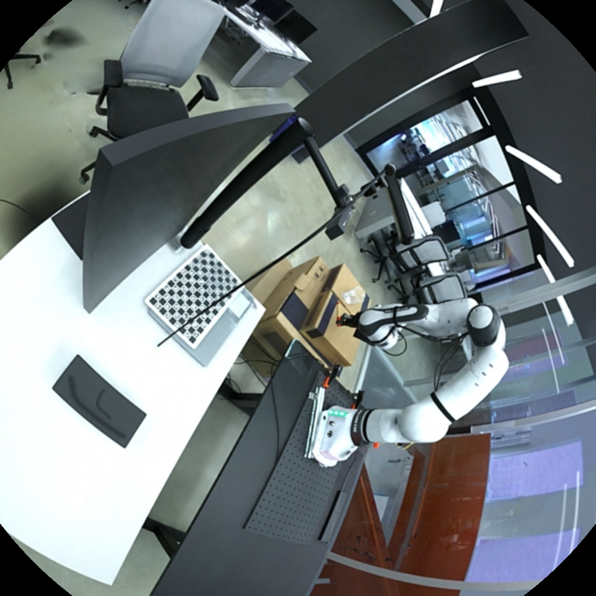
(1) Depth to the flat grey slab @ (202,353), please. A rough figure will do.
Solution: 28 in
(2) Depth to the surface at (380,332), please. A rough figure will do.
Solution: 34 in
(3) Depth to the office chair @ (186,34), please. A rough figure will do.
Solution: 29 in
